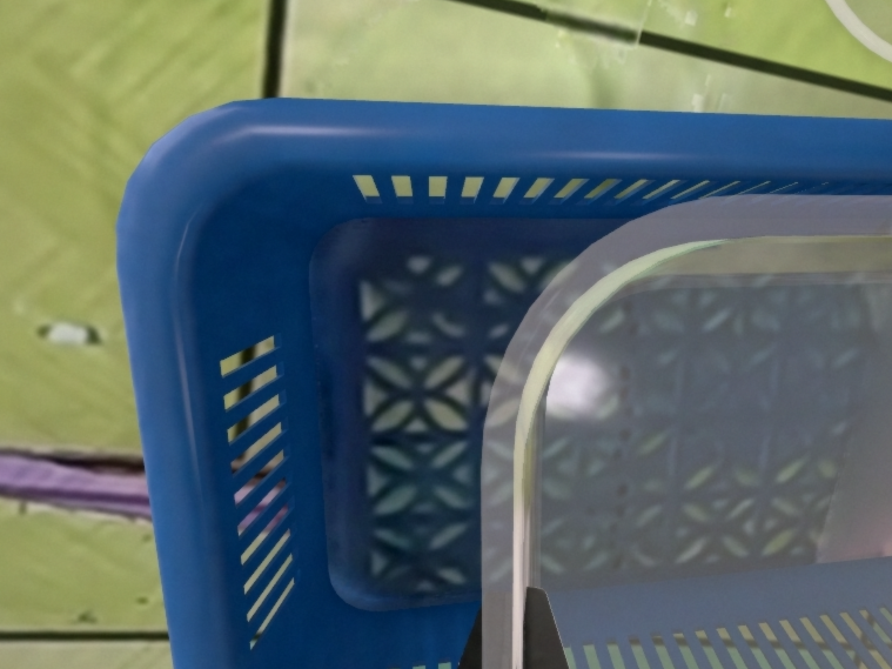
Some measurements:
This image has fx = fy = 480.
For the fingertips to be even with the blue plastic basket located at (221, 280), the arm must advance 2cm.
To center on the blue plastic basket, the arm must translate left.
